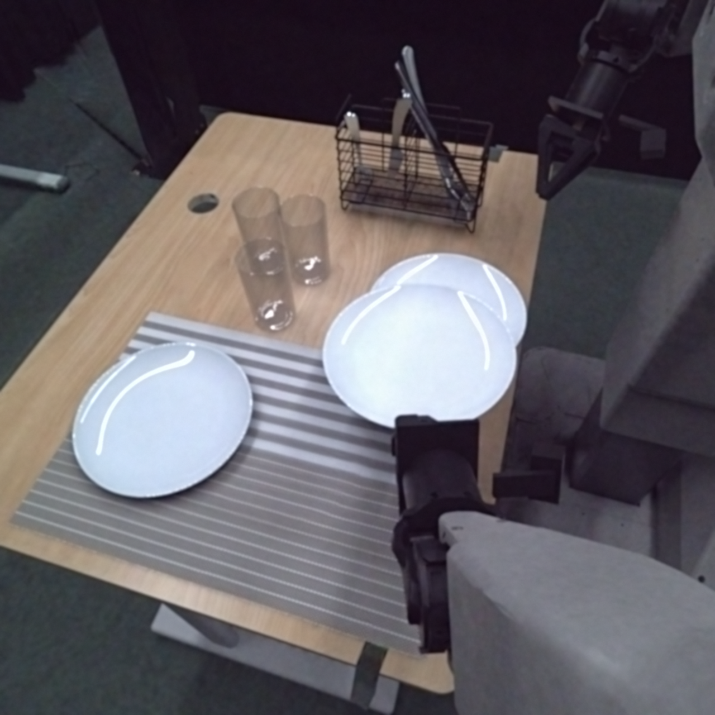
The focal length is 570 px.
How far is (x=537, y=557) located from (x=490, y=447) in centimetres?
36.0

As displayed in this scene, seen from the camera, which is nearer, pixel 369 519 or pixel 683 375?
pixel 369 519

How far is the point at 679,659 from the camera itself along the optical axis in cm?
18.6

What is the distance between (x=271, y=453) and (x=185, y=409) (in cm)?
11.9

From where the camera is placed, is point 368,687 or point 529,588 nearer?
point 529,588

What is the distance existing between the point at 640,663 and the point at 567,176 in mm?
651

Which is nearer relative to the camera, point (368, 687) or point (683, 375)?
point (368, 687)

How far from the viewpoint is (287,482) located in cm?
61.1

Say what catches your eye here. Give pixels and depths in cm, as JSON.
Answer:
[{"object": "white plate", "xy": [413, 341], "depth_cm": 62.4}, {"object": "clear glass", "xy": [311, 253], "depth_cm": 73.2}, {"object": "table knife", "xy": [401, 113], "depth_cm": 66.6}, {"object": "black wire cutlery basket", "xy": [359, 189], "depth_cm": 85.2}]

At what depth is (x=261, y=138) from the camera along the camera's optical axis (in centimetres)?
99.8

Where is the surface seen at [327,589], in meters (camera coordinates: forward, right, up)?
(0.544, -0.029, -0.221)

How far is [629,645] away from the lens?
0.650 feet

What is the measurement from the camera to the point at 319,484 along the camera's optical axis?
608 millimetres

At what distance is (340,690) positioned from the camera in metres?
1.036

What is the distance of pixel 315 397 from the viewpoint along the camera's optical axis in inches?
26.49

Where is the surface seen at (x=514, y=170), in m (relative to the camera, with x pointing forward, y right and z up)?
(0.918, 0.252, 0.302)

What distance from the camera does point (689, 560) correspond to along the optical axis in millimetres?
839

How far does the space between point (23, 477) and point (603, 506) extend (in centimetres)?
90.0
